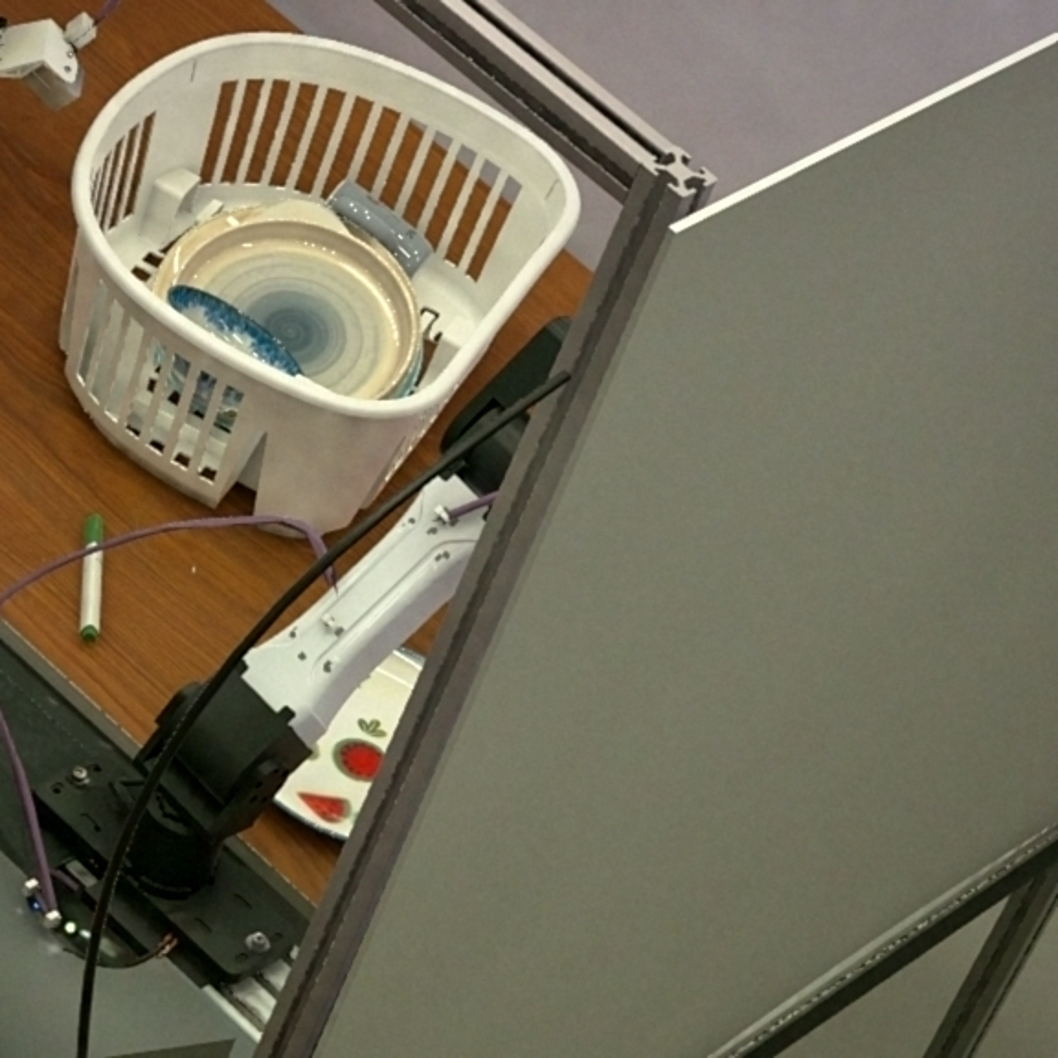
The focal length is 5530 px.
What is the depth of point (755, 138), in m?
4.189
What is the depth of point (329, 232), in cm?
415.4
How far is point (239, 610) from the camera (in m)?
3.941
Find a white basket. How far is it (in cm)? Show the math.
Position in the image: (300, 461)
Edges: (95, 121), (457, 388)
Size in pixels = sqrt((457 - 95)**2 + (388 - 121)**2) = 450 px
True size ~ 34.2 cm
Distance = focal length * true size / size in pixels = 5530 * 34.2 / 450 = 420.3 cm
